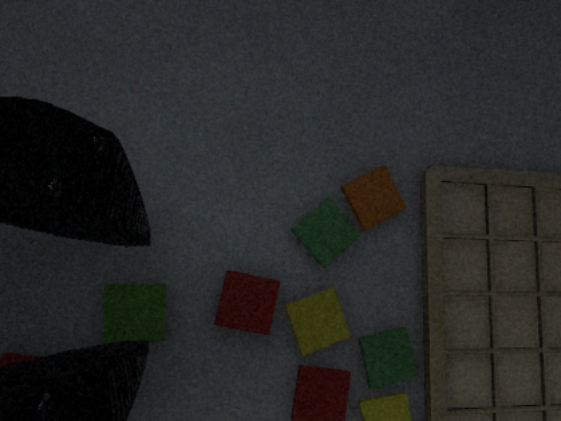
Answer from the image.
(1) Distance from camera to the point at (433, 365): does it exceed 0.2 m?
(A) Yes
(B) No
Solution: (A) Yes
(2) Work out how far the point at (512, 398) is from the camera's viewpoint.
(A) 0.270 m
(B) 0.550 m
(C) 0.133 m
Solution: (A) 0.270 m
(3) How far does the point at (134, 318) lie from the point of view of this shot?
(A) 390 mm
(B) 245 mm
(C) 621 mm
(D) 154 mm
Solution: (B) 245 mm
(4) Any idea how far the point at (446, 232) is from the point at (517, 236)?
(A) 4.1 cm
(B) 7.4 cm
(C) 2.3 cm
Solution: (A) 4.1 cm
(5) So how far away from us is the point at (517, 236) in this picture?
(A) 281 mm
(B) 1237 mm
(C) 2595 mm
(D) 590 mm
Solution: (A) 281 mm
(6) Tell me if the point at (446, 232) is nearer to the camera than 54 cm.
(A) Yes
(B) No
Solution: (A) Yes
